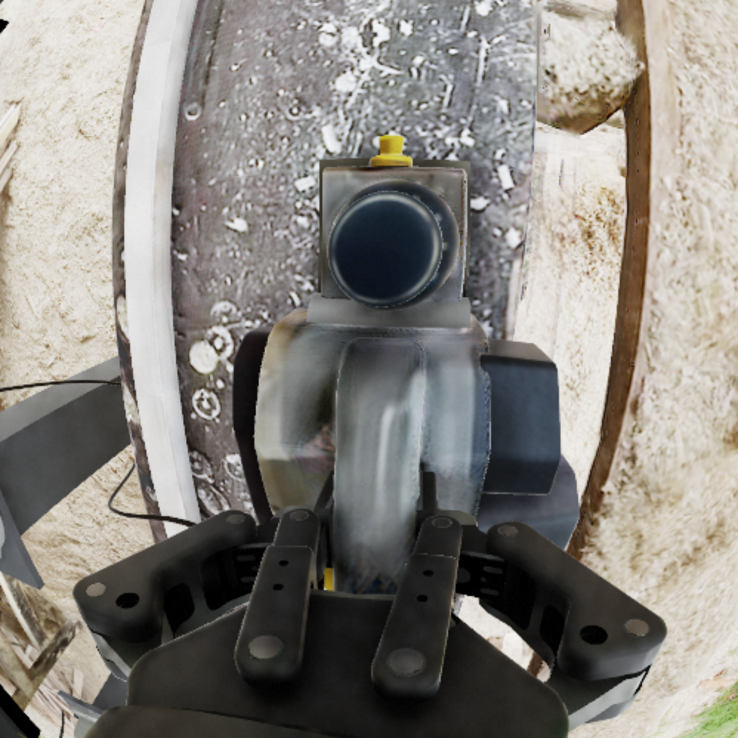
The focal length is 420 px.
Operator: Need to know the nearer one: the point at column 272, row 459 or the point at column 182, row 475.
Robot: The point at column 272, row 459
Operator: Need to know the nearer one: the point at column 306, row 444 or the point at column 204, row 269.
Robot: The point at column 306, row 444
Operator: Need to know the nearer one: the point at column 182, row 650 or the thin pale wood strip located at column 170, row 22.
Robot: The point at column 182, row 650
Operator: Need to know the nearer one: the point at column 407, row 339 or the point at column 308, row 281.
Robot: The point at column 407, row 339
